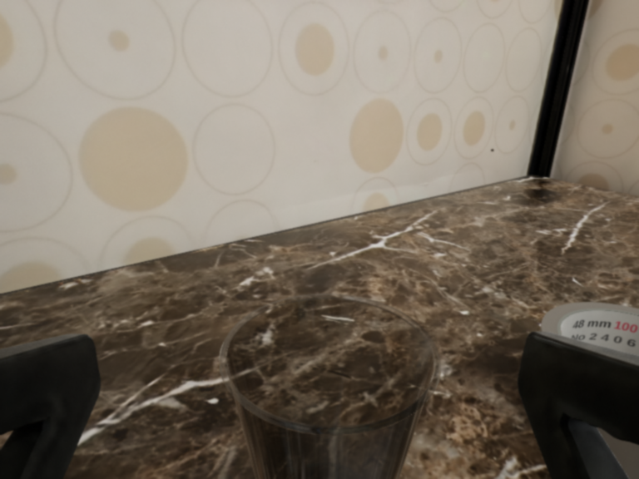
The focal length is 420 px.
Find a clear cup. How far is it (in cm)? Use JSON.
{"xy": [338, 422], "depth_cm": 20.2}
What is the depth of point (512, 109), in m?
0.780
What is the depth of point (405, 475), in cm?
20.4
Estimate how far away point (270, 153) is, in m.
0.525
